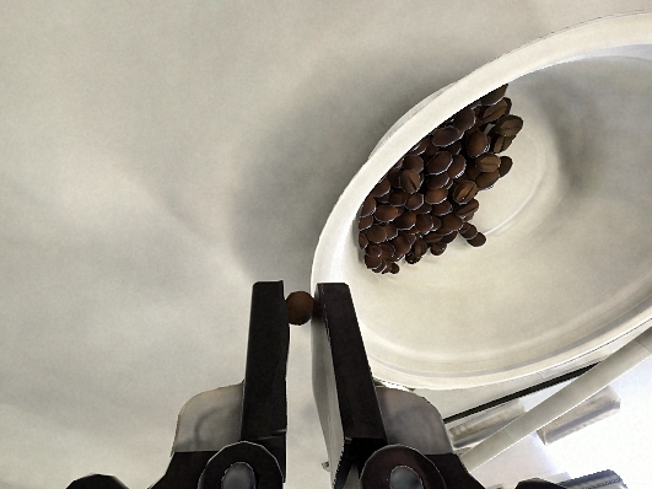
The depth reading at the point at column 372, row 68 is 5.9 inches.
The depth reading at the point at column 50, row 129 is 5.3 inches.
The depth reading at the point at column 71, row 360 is 8.6 inches.
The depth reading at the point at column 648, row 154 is 6.6 inches.
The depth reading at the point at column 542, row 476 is 17.9 inches.
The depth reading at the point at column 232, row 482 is 2.1 inches.
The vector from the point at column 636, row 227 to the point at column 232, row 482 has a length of 7.6 inches.
